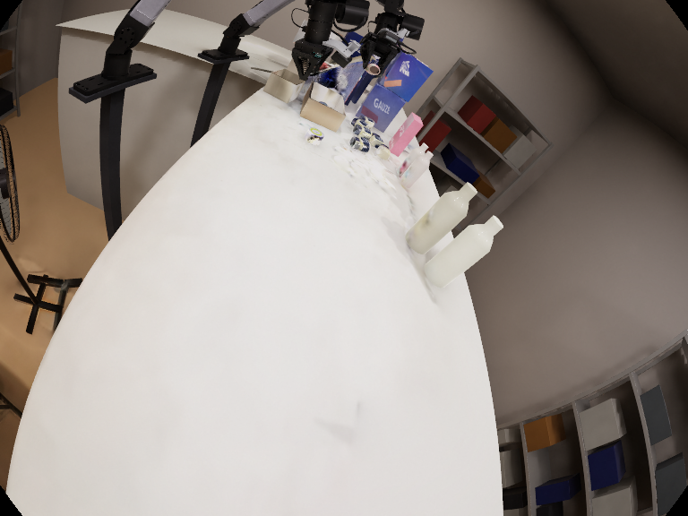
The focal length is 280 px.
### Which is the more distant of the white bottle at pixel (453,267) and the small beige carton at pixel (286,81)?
the small beige carton

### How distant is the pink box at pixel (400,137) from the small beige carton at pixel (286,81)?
approximately 14.9 inches

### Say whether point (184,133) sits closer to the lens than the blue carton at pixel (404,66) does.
no

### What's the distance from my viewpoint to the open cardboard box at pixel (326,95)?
approximately 31.7 inches

